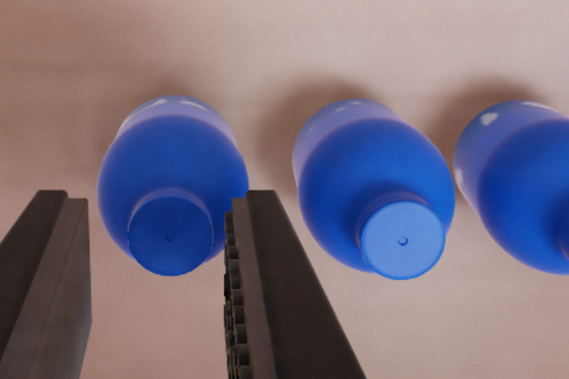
1. Should you shift left or right to be lined up with the blue container at column 508, row 150?
Right
2. What's the remaining forward stroke to the blue container at column 508, row 150? Roughly is fine.
2 cm
3. Left/right offset of the spot at column 539, row 158 with respect to the end effector? Roughly is fine.
Right by 6 cm
4. What's the camera's distance to the spot at column 232, row 179? Roughly is fine.
14 cm
5. Give the two-axis move, ignoring depth, that centers the gripper on the spot at column 232, row 179. Roughly is fine.
Right by 1 cm; up by 1 cm
6. How far is the spot at column 126, row 186 beyond where the jaws currently end, along the gripper axis? Roughly is fine.
1 cm
